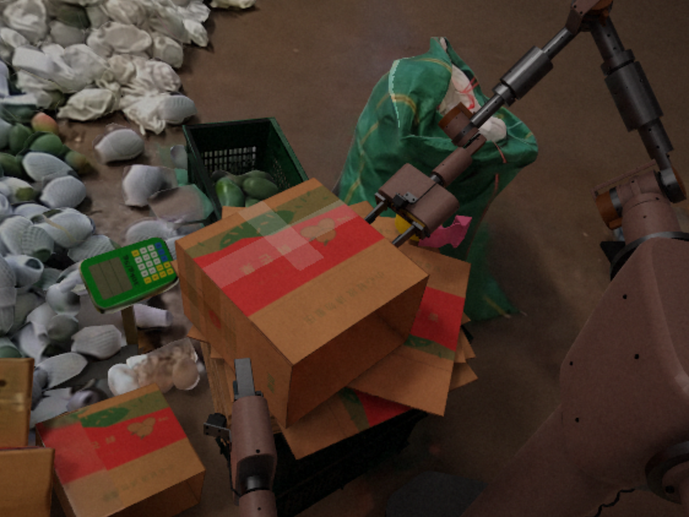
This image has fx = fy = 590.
### Depth to the green digital scale at (142, 271), please. Use a full sentence.
The range from the camera to the green digital scale at (142, 271) is 1.7 meters.

### How far from the camera would you say the spot at pixel (412, 104) is? Use a full sentence.
In this image, the depth of the spot at pixel (412, 104) is roughly 1.6 meters.

### How far from the camera would you say the spot at pixel (163, 482) is? Use a full sentence.
The range from the camera to the spot at pixel (163, 482) is 1.4 meters.

### Work out how much farther the spot at pixel (385, 452) lies from the camera than the spot at pixel (315, 211) does. Use a full sentence.
Along the viewing axis, the spot at pixel (385, 452) lies beyond the spot at pixel (315, 211) by 0.7 meters.

### How far back from the lens is the spot at pixel (502, 512)? Use a full sentence.
From the viewpoint of this photo, the spot at pixel (502, 512) is 1.2 meters away.

### Which has more distance from the camera: the spot at pixel (682, 249) or the spot at pixel (363, 248)? Use a full sentence.
When the spot at pixel (363, 248) and the spot at pixel (682, 249) are compared by camera distance, the farther is the spot at pixel (363, 248).

